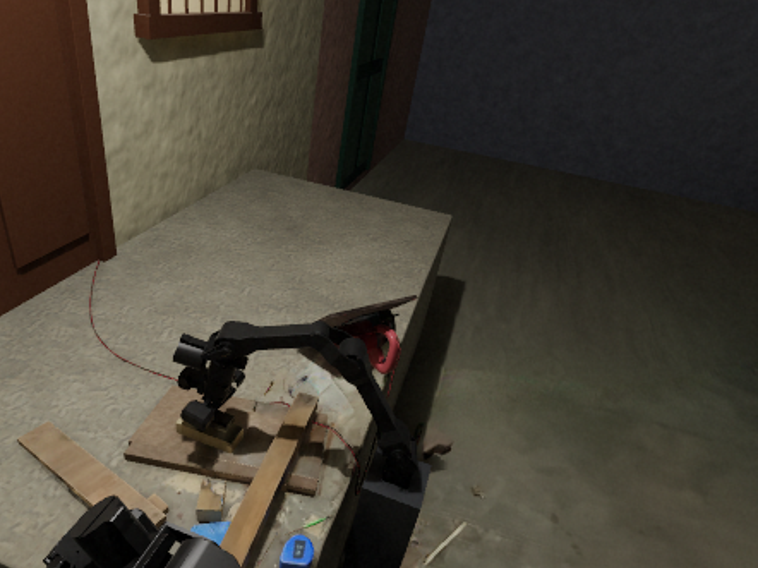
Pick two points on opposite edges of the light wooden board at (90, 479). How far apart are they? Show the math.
Real size ~ 8.6 cm
Edge pixels: (79, 497), (102, 463)
Size in the image = sqrt((102 - 79)**2 + (497 - 463)**2) = 41 px
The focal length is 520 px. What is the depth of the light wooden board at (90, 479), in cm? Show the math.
Depth = focal length * real size / size in the image = 520 * 8.6 / 41 = 109.1 cm
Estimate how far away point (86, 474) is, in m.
1.111
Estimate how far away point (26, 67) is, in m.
1.400
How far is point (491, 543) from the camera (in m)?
1.990
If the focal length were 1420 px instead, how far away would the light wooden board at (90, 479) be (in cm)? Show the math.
Depth = focal length * real size / size in the image = 1420 * 8.6 / 41 = 297.9 cm
